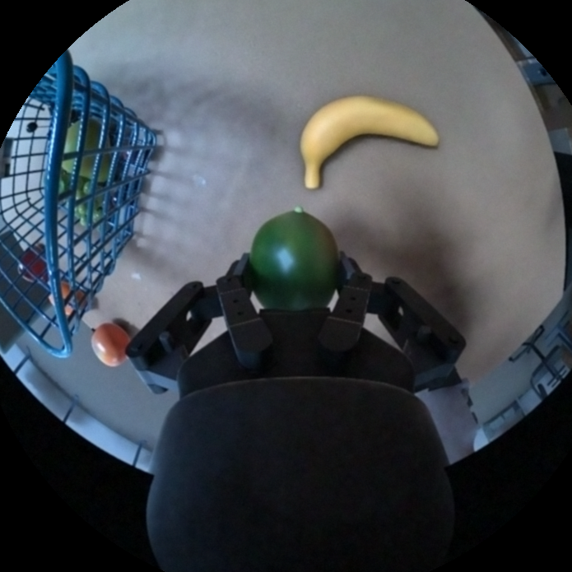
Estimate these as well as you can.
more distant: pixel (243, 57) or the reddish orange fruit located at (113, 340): The reddish orange fruit located at (113, 340)
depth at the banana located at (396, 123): 14.9 centimeters
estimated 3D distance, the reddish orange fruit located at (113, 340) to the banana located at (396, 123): 47.4 centimeters
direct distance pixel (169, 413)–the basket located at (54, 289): 12.4 centimeters
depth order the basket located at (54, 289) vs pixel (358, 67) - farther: Pixel (358, 67)
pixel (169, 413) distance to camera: 3.7 centimeters
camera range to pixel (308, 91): 16.3 centimeters
